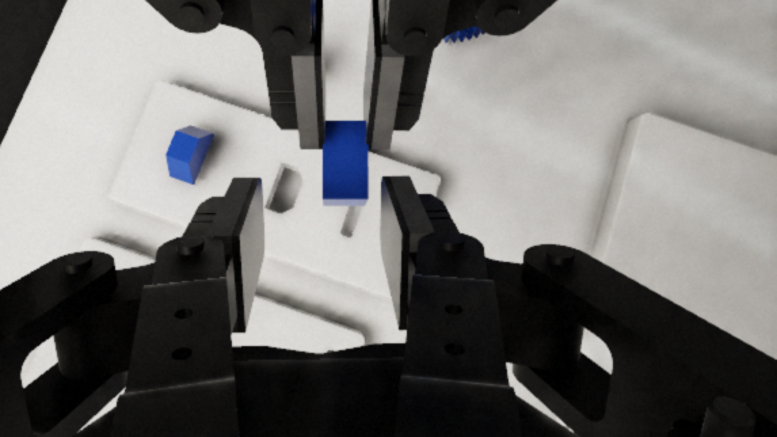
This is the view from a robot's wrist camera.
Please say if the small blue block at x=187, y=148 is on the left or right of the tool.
Left
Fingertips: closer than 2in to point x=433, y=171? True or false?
False
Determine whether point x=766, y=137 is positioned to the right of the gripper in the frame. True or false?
True
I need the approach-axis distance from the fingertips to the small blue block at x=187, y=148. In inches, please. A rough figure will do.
Approximately 3in
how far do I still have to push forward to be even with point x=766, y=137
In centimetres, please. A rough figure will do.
Approximately 9cm
